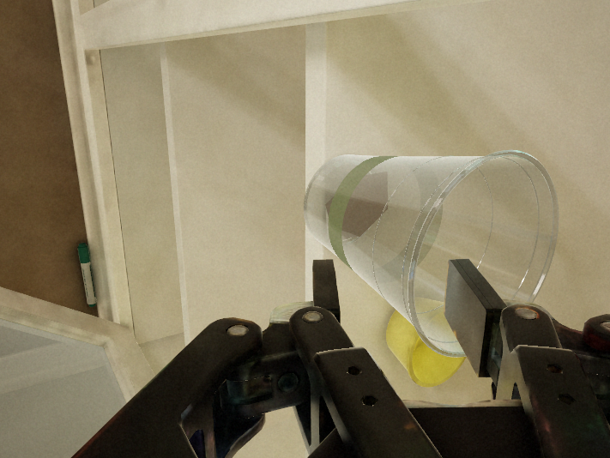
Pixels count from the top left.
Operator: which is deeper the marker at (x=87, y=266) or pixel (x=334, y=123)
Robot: marker at (x=87, y=266)
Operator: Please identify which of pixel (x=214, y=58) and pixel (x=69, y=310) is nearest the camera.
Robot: pixel (x=214, y=58)
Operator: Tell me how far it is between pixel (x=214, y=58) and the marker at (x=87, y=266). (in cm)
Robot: 53.9
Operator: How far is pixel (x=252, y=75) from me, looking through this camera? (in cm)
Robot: 54.0
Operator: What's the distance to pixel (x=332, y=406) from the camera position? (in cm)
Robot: 8.9
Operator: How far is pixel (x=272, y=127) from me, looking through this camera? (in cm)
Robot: 56.9
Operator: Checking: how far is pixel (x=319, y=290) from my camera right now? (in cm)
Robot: 14.3
